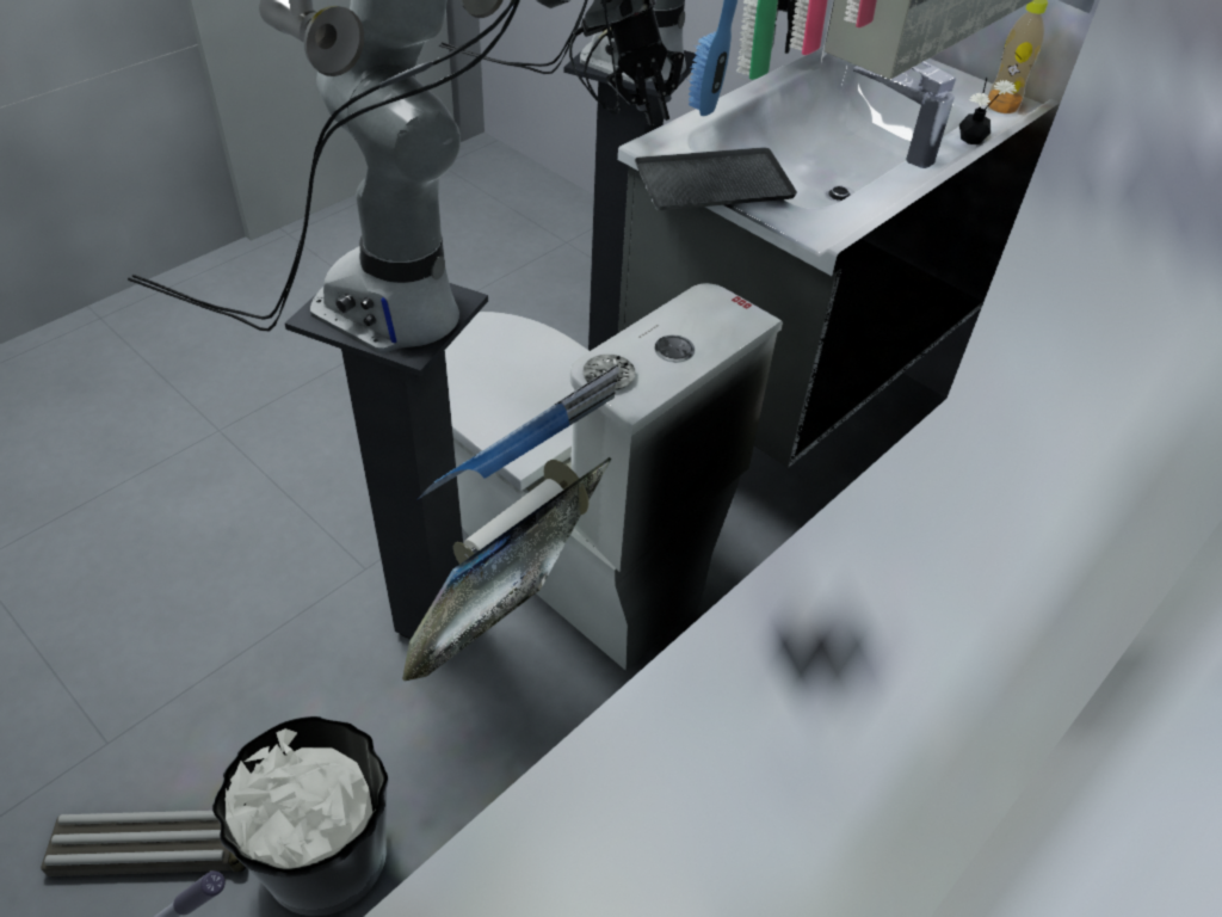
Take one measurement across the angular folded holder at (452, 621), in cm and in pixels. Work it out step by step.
True span ~ 38.2 cm
Edges: (408, 645), (604, 471)
Span in pixels = sqrt((604 - 408)**2 + (645 - 471)**2) = 262 px
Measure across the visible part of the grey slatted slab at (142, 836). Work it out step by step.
True span ~ 10.1 cm
Edges: (142, 812), (143, 872)
Span in pixels = sqrt((143 - 142)**2 + (872 - 812)**2) = 60 px
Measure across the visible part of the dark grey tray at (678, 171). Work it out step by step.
True span ~ 26.7 cm
Edges: (644, 184), (784, 173)
Span in pixels = sqrt((784 - 644)**2 + (184 - 173)**2) = 140 px
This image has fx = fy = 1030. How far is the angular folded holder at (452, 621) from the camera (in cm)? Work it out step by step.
Distance = focal length * true span / span in pixels = 1030 * 38.2 / 262 = 150.2 cm
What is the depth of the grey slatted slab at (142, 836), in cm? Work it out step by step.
Distance = focal length * true span / span in pixels = 1030 * 10.1 / 60 = 173.4 cm
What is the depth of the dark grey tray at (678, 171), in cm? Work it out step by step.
Distance = focal length * true span / span in pixels = 1030 * 26.7 / 140 = 196.4 cm
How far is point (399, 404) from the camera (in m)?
1.619
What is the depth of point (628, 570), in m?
1.849
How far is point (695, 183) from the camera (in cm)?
188.0
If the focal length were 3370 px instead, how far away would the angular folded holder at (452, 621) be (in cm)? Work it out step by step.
Distance = focal length * true span / span in pixels = 3370 * 38.2 / 262 = 491.4 cm
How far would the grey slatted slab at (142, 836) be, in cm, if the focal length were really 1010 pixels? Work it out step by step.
Distance = focal length * true span / span in pixels = 1010 * 10.1 / 60 = 170.0 cm
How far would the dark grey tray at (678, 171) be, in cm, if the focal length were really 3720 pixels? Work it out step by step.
Distance = focal length * true span / span in pixels = 3720 * 26.7 / 140 = 709.5 cm
